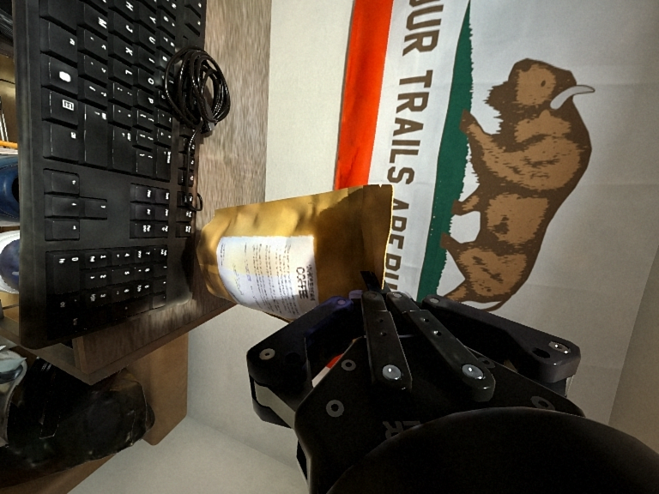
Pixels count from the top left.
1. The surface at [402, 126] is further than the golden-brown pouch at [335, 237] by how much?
Around 19.3 inches.
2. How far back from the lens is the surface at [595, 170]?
Around 21.9 inches.
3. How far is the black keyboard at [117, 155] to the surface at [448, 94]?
Around 28.6 inches.
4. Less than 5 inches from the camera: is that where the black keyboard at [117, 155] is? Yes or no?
No.
